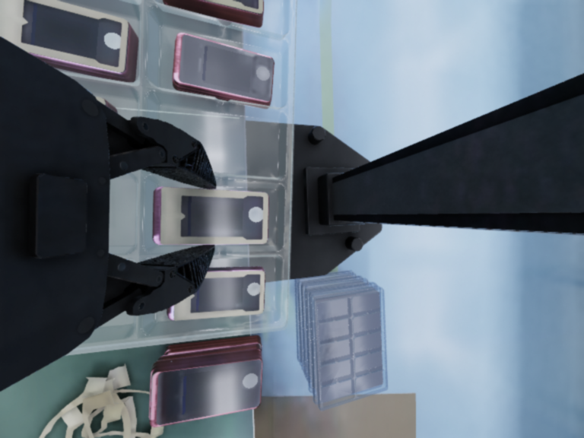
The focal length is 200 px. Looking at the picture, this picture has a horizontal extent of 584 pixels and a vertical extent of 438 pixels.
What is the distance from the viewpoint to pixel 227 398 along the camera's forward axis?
19.8cm

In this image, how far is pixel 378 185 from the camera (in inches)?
17.09

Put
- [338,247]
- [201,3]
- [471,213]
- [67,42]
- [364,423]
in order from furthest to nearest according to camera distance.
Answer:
[364,423], [338,247], [471,213], [201,3], [67,42]

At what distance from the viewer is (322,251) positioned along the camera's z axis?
76.8cm

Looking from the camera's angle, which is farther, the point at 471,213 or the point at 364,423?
the point at 364,423

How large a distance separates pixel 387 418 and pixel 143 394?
161.0 centimetres

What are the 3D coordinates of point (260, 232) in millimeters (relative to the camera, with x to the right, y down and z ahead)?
(-31, 13, 197)

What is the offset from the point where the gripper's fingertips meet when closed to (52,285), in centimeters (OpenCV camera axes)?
(1.4, 2.0, -14.2)

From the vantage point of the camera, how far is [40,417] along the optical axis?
19.8 cm

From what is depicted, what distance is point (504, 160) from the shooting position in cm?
22.6

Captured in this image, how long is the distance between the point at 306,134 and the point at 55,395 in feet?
2.598

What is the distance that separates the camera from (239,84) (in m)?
0.218

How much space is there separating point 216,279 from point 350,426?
1.524m

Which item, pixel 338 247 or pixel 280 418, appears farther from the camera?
pixel 280 418

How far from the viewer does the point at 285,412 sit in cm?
104.8

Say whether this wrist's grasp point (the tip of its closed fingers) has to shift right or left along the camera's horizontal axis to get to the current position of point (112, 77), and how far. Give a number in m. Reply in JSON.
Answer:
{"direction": "left", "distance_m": 0.100}

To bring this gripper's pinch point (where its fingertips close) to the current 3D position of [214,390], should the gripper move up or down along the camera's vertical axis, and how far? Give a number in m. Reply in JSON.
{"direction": "down", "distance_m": 0.171}

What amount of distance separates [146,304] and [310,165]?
709mm

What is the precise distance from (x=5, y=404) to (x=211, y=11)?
451 millimetres

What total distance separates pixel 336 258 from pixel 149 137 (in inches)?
29.61

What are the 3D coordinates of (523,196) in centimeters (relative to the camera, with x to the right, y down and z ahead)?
(24.8, -2.4, 21.2)

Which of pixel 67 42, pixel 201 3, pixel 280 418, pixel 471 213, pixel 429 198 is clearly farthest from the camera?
pixel 280 418

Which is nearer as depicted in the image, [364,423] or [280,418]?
[280,418]

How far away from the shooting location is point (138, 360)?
0.218 metres

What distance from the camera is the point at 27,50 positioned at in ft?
0.571

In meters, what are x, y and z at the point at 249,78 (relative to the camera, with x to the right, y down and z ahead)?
(-0.047, -0.157, 0.221)

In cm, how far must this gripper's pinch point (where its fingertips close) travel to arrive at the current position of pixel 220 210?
1.5
